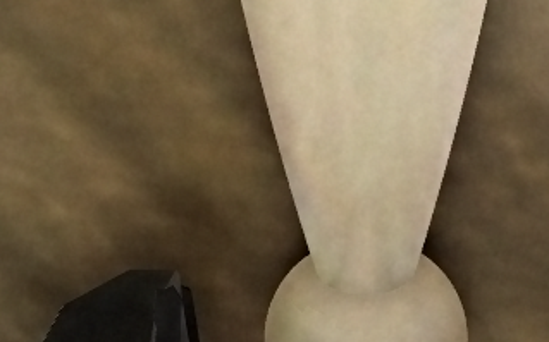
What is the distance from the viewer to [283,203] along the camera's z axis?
147mm

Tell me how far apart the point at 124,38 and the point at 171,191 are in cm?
1.7

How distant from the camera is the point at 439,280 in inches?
5.40

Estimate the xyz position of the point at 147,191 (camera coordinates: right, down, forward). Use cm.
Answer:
(-1.3, 0.2, 14.8)

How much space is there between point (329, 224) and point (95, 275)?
1.43 inches

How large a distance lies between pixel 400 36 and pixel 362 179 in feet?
0.050

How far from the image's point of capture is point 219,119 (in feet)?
0.469

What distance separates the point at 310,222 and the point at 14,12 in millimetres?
36

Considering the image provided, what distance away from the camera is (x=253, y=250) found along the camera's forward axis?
15.0 cm

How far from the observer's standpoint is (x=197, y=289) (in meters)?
0.153

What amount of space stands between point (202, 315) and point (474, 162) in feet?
0.116

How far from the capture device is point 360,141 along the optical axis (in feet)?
0.391

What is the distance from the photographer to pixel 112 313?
0.424 feet

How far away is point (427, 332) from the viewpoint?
0.436ft

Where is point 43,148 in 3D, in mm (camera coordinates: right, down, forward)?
(-23, -2, 146)

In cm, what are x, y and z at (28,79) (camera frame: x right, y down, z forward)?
(-2.4, -0.9, 14.3)

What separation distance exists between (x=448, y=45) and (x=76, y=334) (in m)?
0.043

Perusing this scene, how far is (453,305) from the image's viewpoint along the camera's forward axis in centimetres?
13.7
